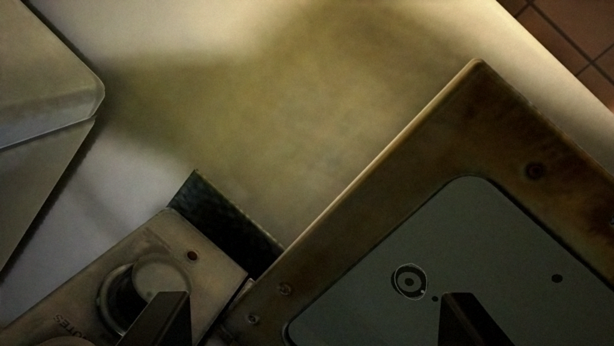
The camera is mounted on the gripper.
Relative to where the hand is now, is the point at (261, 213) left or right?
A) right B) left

B

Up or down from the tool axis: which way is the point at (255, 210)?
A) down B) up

A

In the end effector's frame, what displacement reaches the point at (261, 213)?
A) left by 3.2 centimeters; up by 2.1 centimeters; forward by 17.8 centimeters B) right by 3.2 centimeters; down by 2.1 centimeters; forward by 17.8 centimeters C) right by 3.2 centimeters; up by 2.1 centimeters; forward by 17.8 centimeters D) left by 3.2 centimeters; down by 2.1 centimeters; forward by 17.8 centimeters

D

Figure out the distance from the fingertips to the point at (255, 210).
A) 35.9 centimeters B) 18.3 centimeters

B

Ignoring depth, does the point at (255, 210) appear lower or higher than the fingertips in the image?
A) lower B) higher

B

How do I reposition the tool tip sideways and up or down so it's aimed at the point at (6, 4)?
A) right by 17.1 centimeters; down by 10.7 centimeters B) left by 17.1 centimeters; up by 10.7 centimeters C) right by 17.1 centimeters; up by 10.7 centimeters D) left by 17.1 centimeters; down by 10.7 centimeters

B

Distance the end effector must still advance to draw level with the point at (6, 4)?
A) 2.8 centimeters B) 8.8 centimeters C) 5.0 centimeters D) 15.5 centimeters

D

